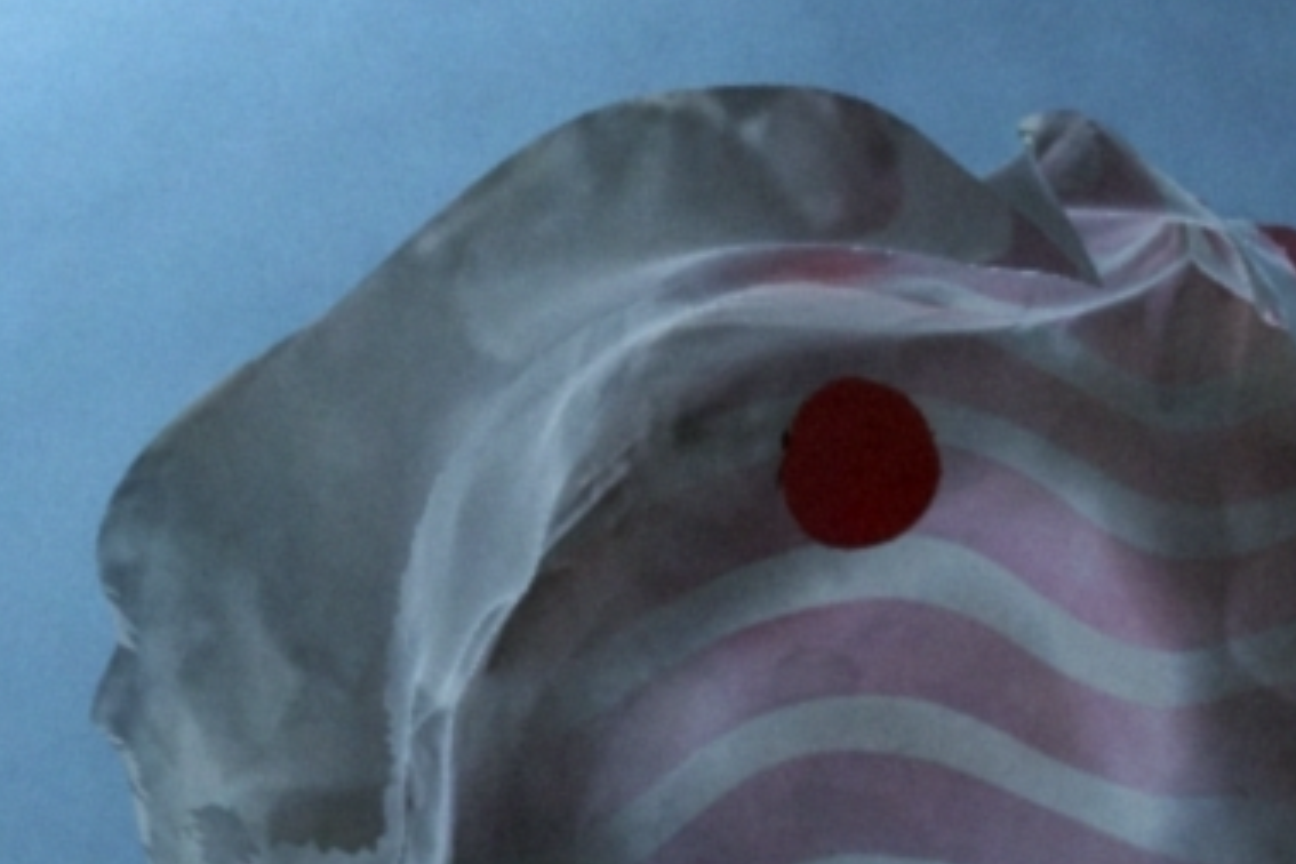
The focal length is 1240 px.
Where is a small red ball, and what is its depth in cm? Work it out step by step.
Location: (838, 488)
Opposite edges: (813, 391), (899, 534)
Span in the image = √((899 − 813)² + (534 − 391)²) = 167 px
Physical span ≈ 4.3 cm
Depth = focal length × physical span ÷ span in the image = 1240 × 4.3 ÷ 167 = 31.9 cm
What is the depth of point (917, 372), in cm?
37.1
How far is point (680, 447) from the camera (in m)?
0.353
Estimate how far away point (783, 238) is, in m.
0.192
